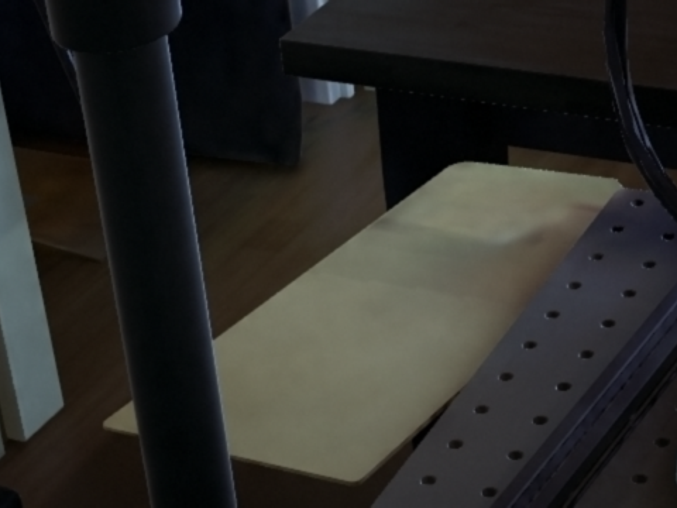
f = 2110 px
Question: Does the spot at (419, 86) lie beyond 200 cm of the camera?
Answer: No

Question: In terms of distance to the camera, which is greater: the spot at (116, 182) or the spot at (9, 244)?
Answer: spot at (9, 244)

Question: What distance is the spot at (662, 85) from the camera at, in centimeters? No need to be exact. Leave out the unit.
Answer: 128

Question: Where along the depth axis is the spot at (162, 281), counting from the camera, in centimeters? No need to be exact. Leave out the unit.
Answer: 73

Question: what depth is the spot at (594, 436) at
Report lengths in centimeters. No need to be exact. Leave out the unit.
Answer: 81

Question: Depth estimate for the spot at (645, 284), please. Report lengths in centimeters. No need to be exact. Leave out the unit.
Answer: 93

